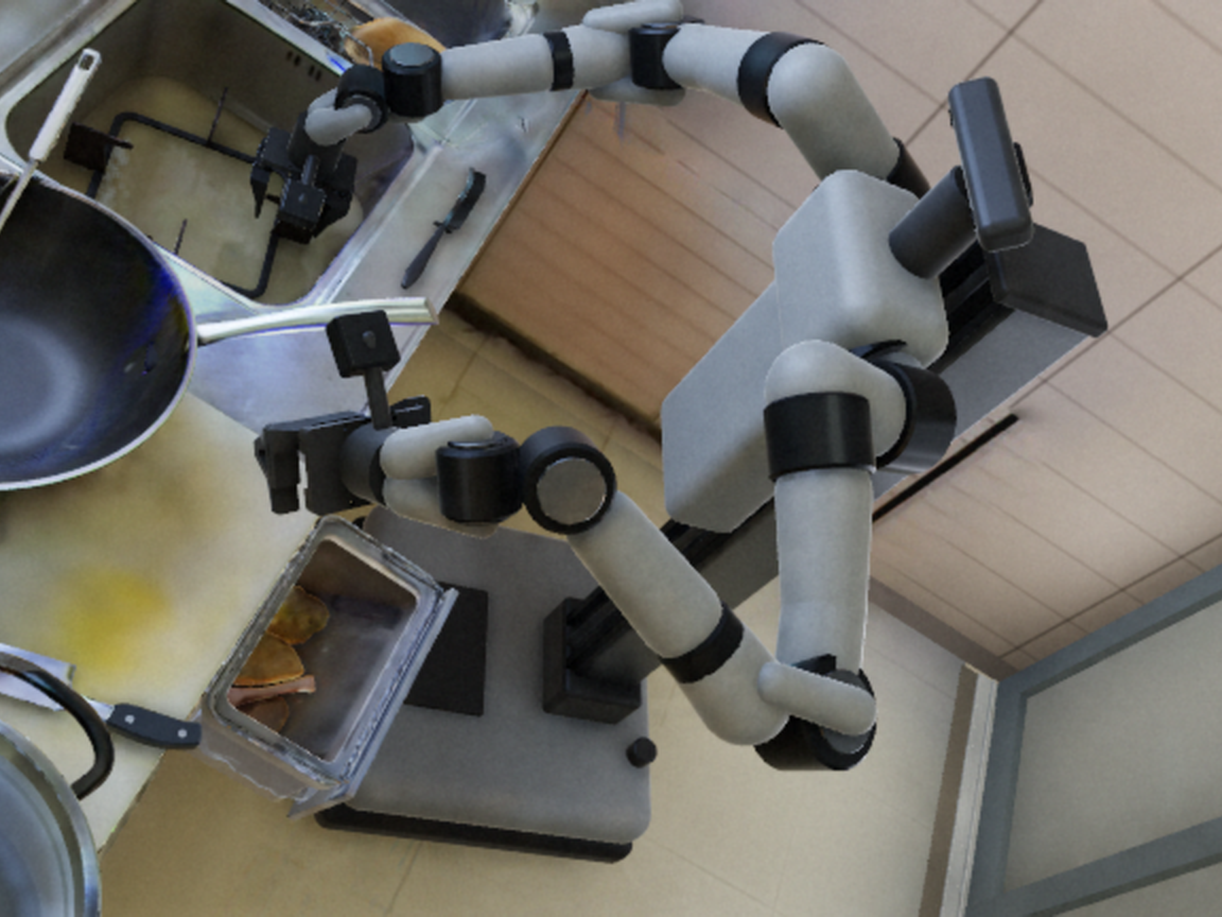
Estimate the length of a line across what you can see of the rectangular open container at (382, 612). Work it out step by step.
Actual size ≈ 26.9 cm
Edge pixels: (250, 789), (399, 556)
Size in the image = sqrt((399 - 250)^2 + (789 - 556)^2) = 277 px
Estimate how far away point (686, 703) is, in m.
2.284
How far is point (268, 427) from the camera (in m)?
0.924
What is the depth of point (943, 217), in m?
1.120
